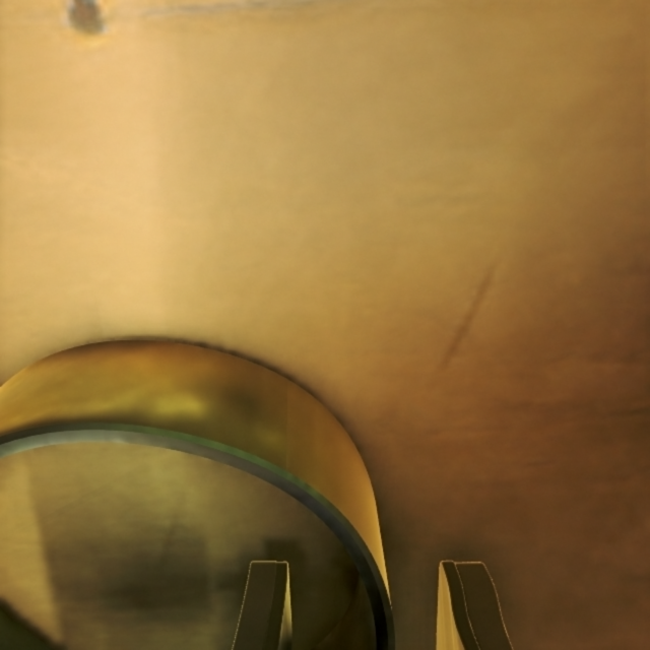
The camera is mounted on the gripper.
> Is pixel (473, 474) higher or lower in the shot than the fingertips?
higher
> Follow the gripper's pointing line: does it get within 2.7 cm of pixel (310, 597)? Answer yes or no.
yes
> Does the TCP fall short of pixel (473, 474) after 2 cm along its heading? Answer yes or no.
no
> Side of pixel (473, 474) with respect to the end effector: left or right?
right
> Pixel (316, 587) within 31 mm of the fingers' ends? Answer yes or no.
yes
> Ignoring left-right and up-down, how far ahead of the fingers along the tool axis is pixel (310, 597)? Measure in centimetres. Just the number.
1.4
